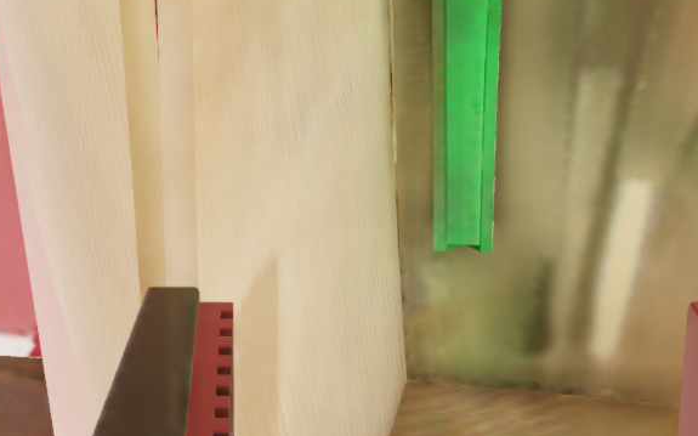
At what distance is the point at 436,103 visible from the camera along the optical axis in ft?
1.03

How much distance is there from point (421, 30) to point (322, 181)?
68 millimetres

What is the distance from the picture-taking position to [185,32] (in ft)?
0.57

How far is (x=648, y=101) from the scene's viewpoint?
0.32 metres

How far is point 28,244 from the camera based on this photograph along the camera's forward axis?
29.4 cm

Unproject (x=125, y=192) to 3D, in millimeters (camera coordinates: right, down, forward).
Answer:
(-24, -3, 185)

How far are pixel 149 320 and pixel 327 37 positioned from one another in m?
0.12

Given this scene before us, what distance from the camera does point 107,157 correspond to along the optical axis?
19.1cm

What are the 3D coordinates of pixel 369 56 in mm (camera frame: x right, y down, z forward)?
(4, -28, 303)

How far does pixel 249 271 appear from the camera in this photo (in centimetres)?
21.3

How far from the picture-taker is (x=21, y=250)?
35.5cm

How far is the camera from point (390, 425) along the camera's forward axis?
1.103 ft

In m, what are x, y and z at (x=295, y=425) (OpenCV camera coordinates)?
(-0.008, 0.030, 0.251)

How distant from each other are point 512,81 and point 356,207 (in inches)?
1.85

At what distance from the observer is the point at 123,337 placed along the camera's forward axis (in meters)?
0.20

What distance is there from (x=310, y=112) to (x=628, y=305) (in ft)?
0.38
